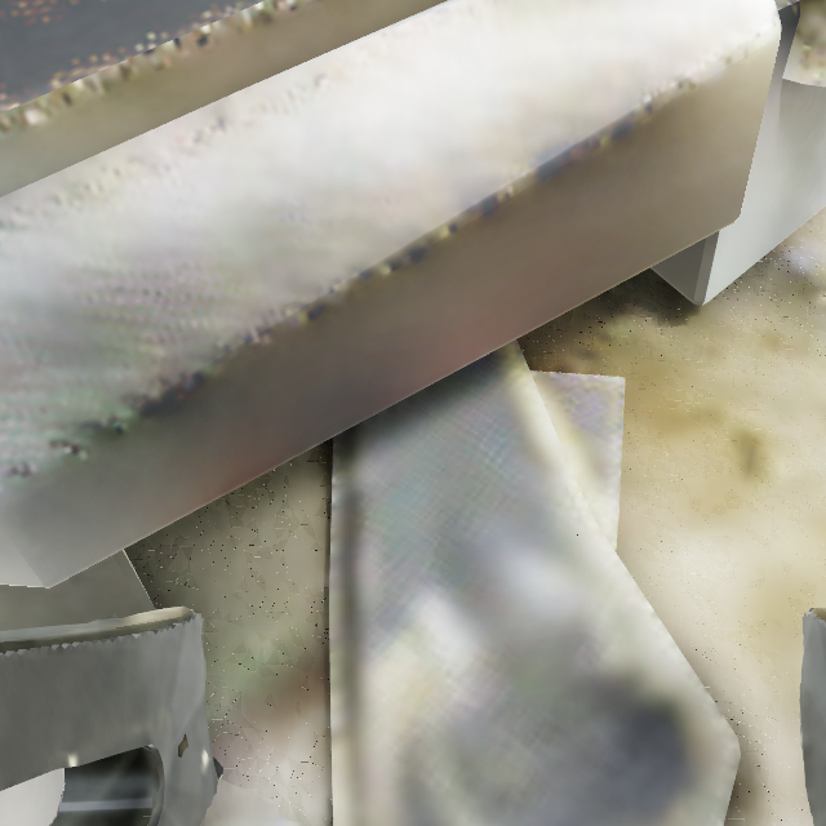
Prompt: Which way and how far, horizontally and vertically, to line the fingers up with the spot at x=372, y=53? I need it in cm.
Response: Left by 1.1 cm and up by 5.3 cm.

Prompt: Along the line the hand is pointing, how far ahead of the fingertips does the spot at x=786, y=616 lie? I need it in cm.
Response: 2.2 cm.

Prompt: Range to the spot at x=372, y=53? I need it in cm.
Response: 8.7 cm.

